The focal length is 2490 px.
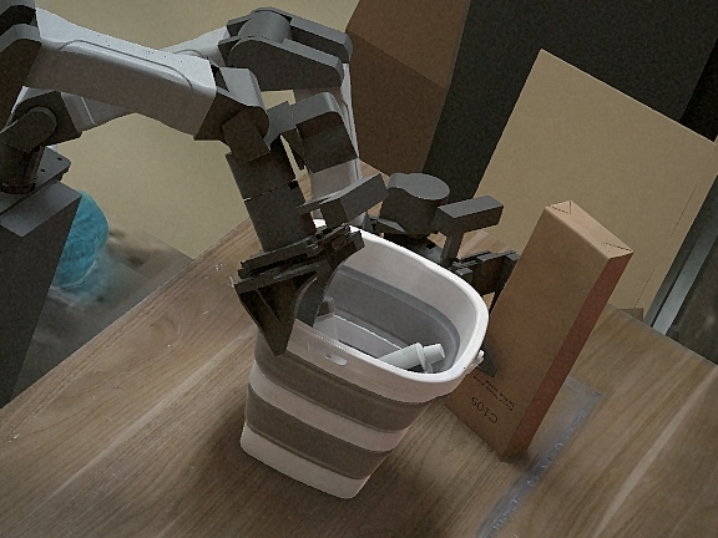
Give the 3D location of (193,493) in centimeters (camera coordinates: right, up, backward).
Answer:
(-16.8, -22.9, -252.7)

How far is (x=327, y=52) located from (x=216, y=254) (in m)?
0.30

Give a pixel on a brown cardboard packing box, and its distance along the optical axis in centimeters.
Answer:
[527, 328], 272.2 centimeters

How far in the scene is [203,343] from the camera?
9.034 ft

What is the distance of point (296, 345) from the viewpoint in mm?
2493

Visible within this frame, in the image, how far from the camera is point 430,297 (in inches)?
104.86

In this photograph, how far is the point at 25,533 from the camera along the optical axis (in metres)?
2.38

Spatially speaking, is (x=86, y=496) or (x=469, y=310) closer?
(x=86, y=496)

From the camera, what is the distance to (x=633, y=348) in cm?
307.4

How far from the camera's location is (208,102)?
92.23 inches

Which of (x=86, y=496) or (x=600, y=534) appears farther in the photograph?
(x=600, y=534)

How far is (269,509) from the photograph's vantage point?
8.366ft

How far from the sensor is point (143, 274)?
4436 millimetres

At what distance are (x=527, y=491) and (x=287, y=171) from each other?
0.53 meters

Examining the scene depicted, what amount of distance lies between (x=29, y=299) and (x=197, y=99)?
26.69 inches

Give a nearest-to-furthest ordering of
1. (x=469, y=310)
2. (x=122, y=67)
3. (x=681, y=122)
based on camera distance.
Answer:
1. (x=122, y=67)
2. (x=469, y=310)
3. (x=681, y=122)

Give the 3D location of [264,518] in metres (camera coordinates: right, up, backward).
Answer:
(-0.096, -0.255, -2.535)

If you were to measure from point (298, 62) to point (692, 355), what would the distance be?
2.357 feet
